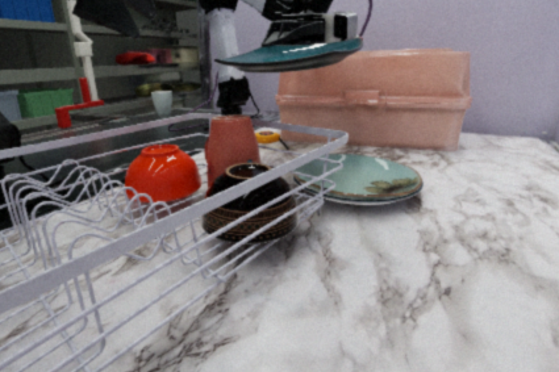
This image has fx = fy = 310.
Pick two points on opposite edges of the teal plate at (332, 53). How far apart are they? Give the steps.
Actual span ≈ 17.4 cm
Edges: (221, 63), (356, 52)
Apparent span = √((356 − 221)² + (63 − 52)²) = 135 px
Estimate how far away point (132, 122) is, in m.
1.113
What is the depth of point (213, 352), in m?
0.228
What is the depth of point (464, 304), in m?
0.264
